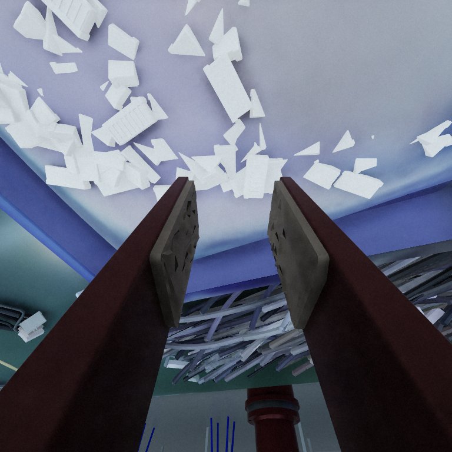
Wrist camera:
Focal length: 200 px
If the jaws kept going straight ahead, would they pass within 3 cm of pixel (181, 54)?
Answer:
No
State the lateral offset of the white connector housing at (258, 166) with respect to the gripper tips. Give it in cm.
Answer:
1.1 cm to the right
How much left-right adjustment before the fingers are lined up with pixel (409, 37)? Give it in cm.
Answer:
5.3 cm to the right
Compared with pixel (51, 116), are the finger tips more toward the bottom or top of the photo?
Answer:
Bottom
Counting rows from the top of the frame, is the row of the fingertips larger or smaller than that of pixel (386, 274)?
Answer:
Smaller
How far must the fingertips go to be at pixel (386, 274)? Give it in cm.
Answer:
About 13.5 cm
